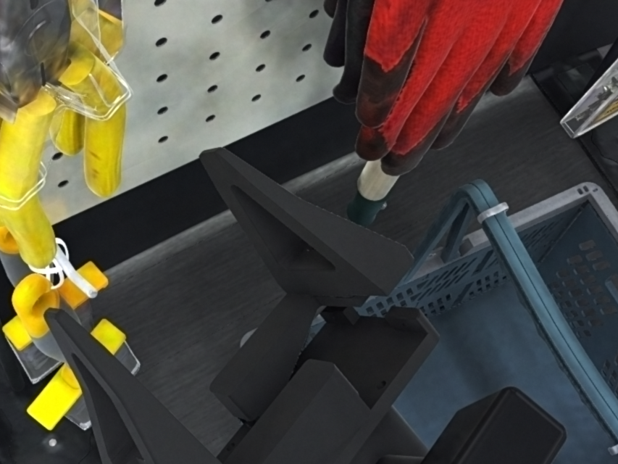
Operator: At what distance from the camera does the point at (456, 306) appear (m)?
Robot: ~0.819 meters.
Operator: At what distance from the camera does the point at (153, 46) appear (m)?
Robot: ~0.434 meters.
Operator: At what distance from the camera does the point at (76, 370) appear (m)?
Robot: ~0.313 meters.
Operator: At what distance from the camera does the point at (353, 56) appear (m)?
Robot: ~0.376 meters.
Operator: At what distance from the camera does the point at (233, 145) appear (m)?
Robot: ~0.729 meters.
